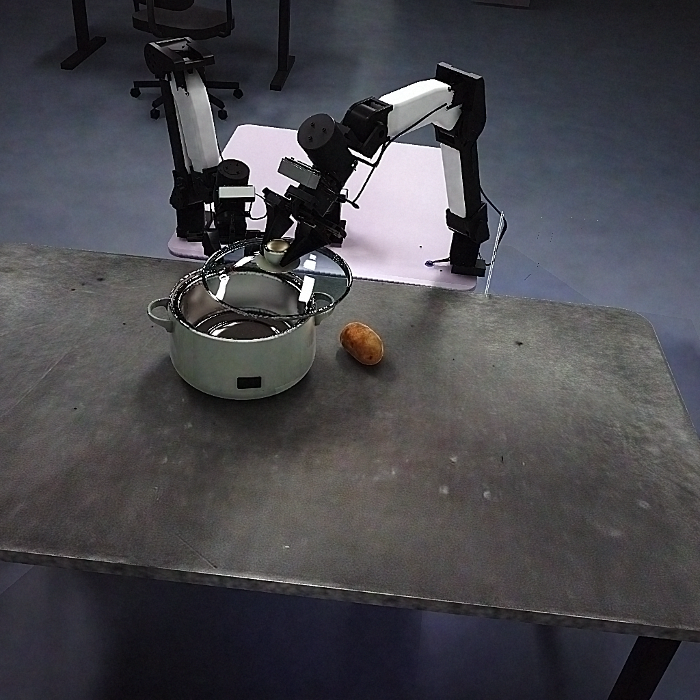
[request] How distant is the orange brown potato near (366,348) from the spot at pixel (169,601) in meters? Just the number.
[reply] 0.89
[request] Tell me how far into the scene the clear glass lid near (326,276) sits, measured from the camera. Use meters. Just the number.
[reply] 1.22
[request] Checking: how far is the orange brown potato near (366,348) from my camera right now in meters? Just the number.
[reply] 1.36
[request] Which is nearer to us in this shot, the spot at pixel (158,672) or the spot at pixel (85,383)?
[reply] spot at pixel (85,383)
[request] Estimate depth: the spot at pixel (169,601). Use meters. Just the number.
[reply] 1.84
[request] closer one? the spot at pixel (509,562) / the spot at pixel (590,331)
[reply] spot at pixel (509,562)
